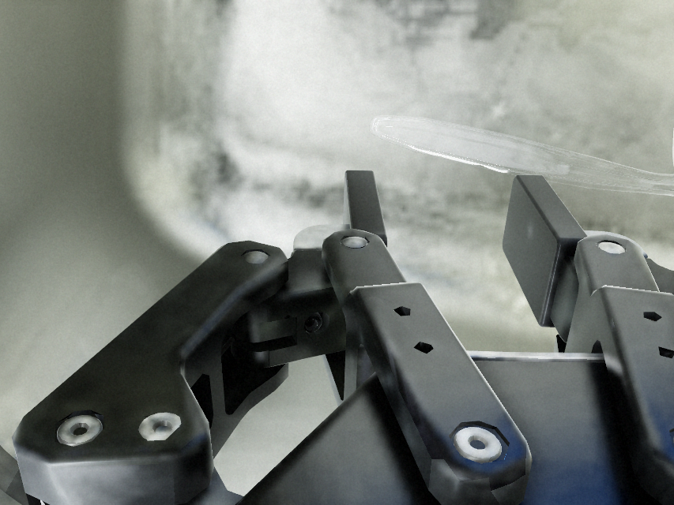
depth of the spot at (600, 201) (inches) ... 10.1
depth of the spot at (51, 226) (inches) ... 7.4
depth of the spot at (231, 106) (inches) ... 9.7
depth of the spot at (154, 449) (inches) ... 3.1
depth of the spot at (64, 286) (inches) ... 7.5
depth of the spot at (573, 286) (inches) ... 5.2
